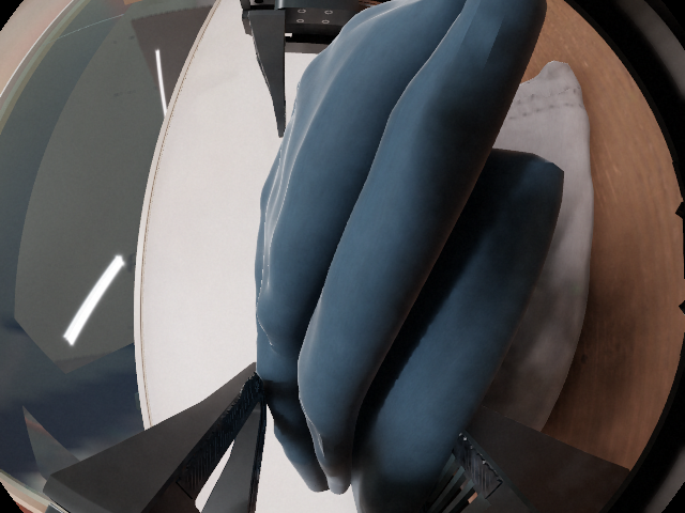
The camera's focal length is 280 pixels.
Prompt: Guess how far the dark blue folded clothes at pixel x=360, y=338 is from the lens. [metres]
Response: 0.038 m, roughly.

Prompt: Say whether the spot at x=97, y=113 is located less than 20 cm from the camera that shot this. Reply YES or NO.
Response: NO

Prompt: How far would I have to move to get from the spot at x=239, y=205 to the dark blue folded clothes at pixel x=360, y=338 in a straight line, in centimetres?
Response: My estimate is 47.7 cm.

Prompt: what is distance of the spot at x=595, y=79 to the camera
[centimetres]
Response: Roughly 6.4 cm.

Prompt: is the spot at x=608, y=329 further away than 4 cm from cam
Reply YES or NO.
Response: YES

